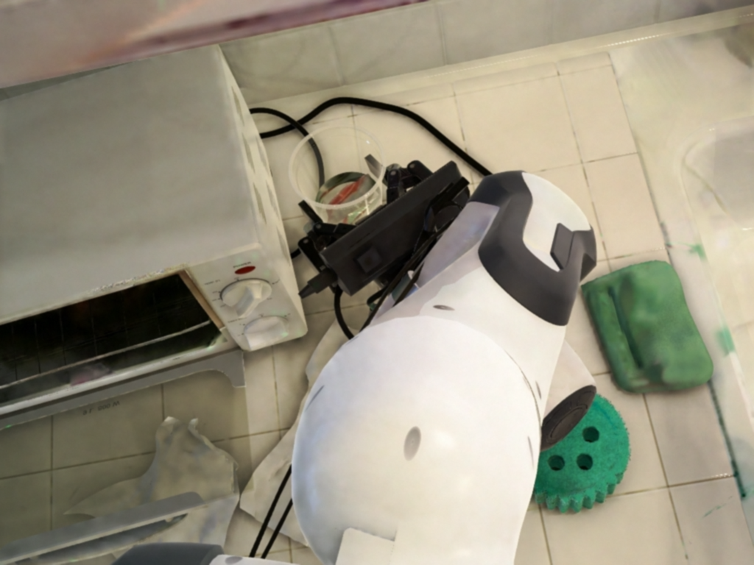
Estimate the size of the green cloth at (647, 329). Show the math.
Physical span ≈ 12.2 cm
Endpoints: (623, 267), (671, 389)
Span in pixels = sqrt((671 - 623)^2 + (389 - 267)^2) = 131 px
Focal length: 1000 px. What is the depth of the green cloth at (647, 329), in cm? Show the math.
Depth = focal length * physical span / span in pixels = 1000 * 12.2 / 131 = 93.1 cm
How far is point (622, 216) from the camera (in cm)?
97.5
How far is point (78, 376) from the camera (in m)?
0.941
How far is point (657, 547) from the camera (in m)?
0.842
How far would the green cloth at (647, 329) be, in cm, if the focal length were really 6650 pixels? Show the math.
Depth = focal length * physical span / span in pixels = 6650 * 12.2 / 131 = 619.3 cm
